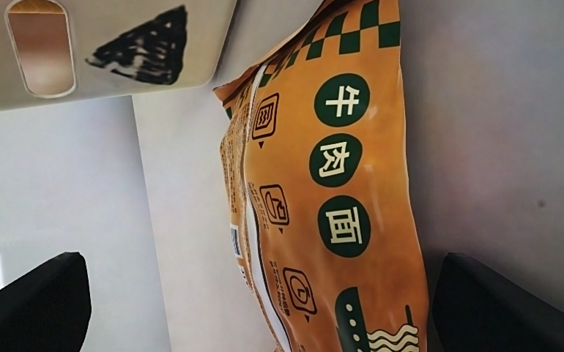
The estimated depth of pixel (52, 8) from the camera is 10 inches.
From the lens, the orange snack bag at (345, 280) is about 5 inches away.
The depth of pixel (169, 78) is 12 inches.
Between pixel (9, 349) and pixel (10, 162), the one that comes first in depth is pixel (9, 349).
The distance between the lens and pixel (362, 244) is 5 inches.
